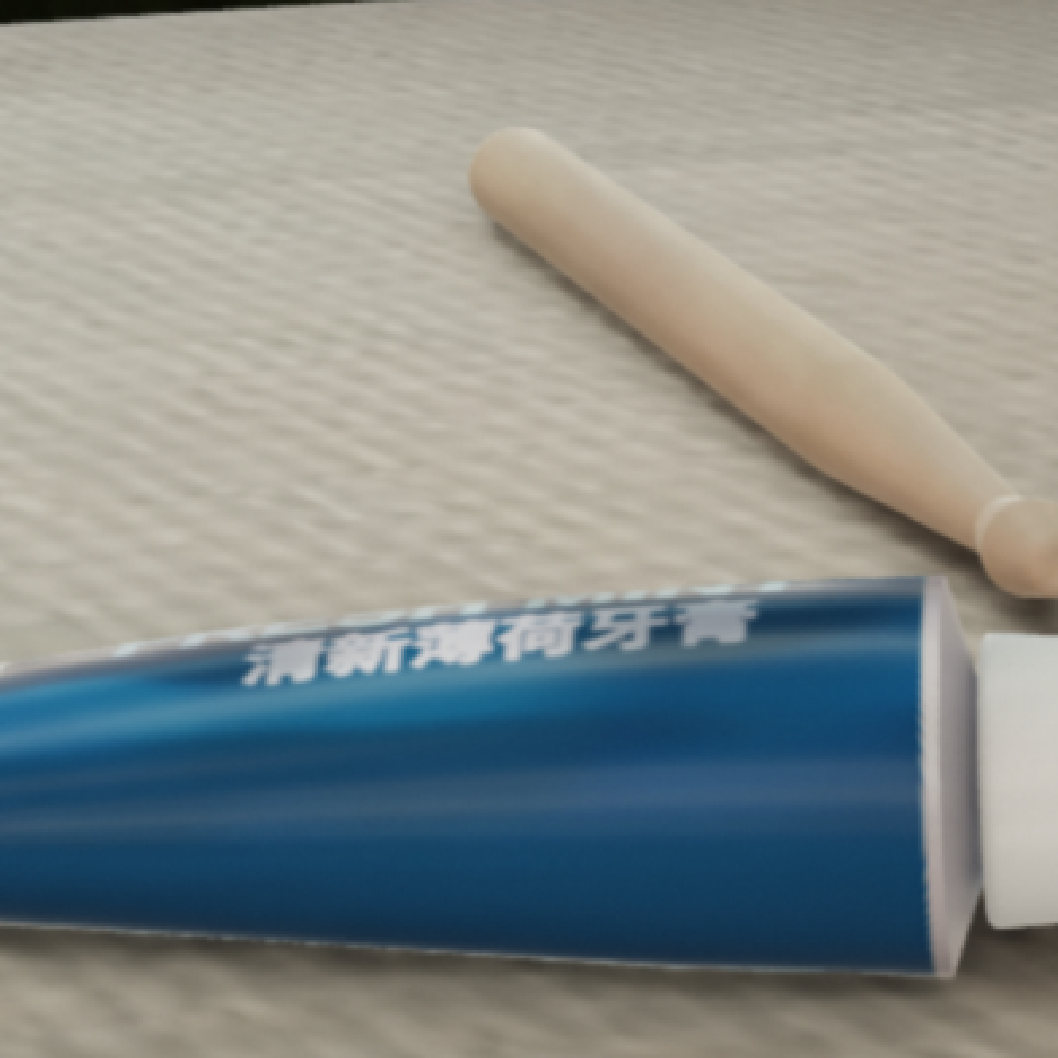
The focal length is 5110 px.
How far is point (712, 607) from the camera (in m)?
0.455
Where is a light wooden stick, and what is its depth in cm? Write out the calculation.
Pixel: (725, 332)
Edges: (745, 413), (812, 315)
Span in the image = √((812 − 745)² + (413 − 315)²) = 119 px
Actual span ≈ 1.5 cm
Depth = focal length × actual span / span in the image = 5110 × 1.5 / 119 = 64.4 cm
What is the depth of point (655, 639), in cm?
45.2
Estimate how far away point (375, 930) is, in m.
0.456
